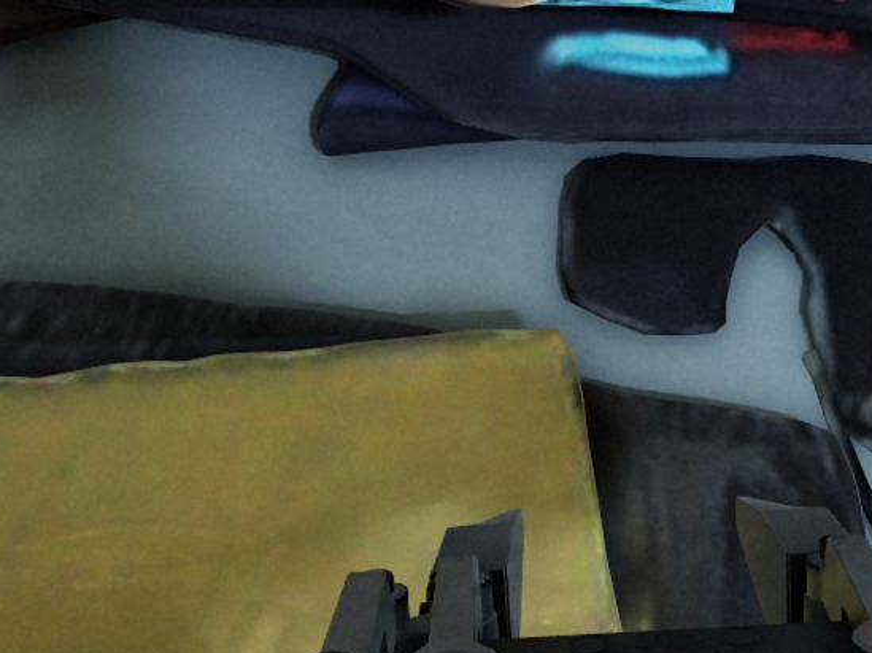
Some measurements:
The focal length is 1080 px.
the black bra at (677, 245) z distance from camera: 326 millimetres
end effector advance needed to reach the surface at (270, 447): 40 millimetres
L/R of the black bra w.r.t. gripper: right
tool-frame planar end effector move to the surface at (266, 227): 106 millimetres to the left, 56 millimetres up
